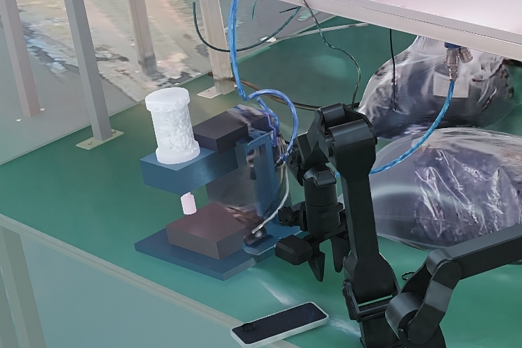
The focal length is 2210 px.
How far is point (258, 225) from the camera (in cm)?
405.3
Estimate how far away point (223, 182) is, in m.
4.16
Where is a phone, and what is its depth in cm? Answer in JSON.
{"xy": [289, 319], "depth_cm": 382.1}
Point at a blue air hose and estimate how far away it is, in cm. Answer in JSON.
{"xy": [421, 143], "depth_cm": 398.0}
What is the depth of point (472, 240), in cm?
297.3
